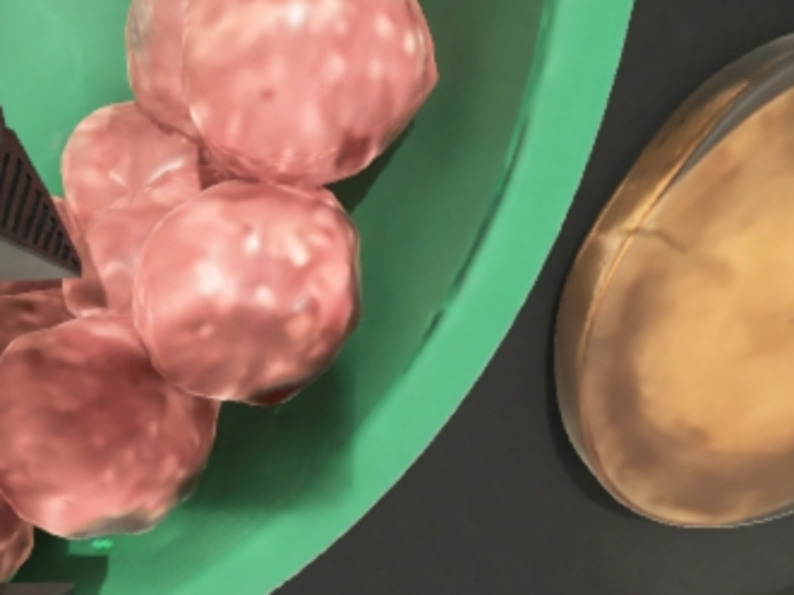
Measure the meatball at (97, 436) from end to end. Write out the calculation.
Real span ≈ 6.8 cm
Endpoints: (6, 348), (172, 509)
Span in pixels = √((172 − 6)² + (509 − 348)²) = 231 px
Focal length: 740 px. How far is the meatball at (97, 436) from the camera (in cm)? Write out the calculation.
Depth = focal length × real span ÷ span in pixels = 740 × 6.8 ÷ 231 = 21.8 cm
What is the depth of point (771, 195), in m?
0.324
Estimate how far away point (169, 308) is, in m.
0.199
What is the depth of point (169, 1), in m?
0.236
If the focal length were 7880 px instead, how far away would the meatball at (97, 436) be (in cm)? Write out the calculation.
Depth = focal length × real span ÷ span in pixels = 7880 × 6.8 ÷ 231 = 232.0 cm
